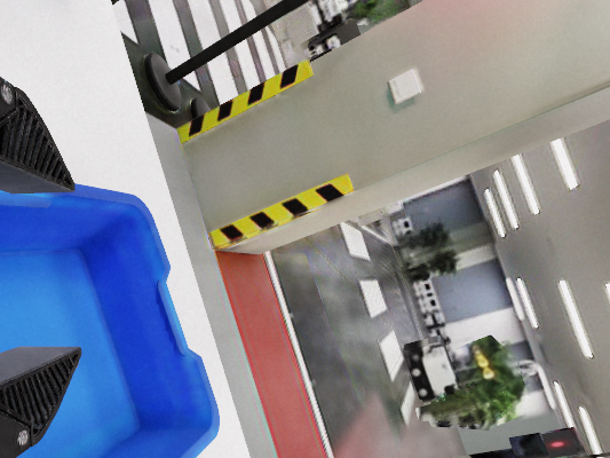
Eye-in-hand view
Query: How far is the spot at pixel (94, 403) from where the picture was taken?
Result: ~37.3 cm
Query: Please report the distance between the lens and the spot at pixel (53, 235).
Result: ~37.3 cm
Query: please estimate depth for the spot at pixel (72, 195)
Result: ~34.1 cm
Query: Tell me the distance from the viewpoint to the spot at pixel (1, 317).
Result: ~32.0 cm
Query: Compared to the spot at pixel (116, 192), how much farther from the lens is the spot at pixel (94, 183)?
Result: ~10.9 cm
